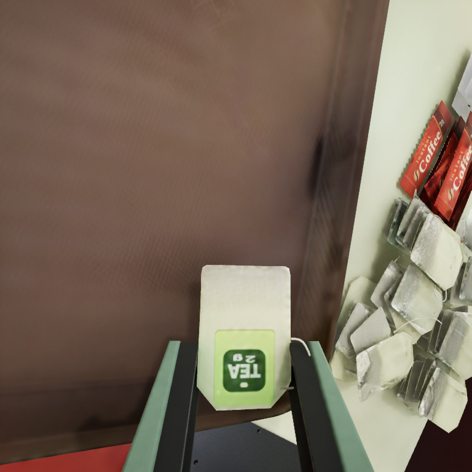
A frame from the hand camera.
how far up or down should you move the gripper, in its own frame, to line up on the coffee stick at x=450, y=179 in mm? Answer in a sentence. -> The vertical component of the coffee stick at x=450, y=179's offset from the gripper axis, in the wrist image, is 32 mm up.
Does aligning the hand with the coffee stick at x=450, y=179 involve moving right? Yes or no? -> Yes
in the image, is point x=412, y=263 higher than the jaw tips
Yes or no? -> Yes.
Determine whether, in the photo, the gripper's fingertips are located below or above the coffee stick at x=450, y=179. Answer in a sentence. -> The gripper's fingertips appear below the coffee stick at x=450, y=179 in the photo.
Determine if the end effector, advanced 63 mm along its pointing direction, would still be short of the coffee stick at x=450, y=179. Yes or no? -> Yes
